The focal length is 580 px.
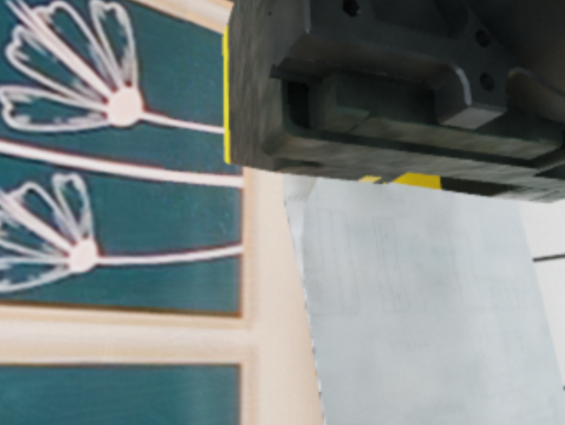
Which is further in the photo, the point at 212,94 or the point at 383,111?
the point at 212,94

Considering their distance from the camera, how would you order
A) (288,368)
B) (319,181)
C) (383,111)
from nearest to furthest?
(383,111)
(319,181)
(288,368)

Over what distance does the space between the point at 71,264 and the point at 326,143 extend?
45.1cm

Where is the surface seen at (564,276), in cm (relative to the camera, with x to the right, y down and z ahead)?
(21.7, 5.0, 45.2)

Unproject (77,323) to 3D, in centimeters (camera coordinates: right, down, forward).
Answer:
(-17.3, 9.3, 48.1)

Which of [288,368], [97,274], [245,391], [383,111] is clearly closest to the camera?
[383,111]

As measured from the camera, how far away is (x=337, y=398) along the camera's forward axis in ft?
0.782

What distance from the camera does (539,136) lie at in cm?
8.9

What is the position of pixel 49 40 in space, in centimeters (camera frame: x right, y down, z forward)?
(-20.7, -15.2, 52.1)

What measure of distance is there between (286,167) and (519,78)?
1.63 inches

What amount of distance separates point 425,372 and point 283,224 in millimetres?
377

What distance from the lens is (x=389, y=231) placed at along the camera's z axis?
0.296 m

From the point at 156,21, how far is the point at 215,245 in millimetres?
234

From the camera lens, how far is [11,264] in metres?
0.459

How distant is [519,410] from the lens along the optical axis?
329 mm

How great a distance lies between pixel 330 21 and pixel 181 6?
596mm

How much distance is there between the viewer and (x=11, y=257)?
460 mm

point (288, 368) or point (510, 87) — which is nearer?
point (510, 87)

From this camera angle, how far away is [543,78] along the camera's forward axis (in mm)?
82

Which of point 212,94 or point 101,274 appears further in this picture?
point 212,94

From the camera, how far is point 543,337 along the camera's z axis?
376 millimetres

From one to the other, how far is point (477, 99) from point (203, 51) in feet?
1.915

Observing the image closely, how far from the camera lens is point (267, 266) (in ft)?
2.034
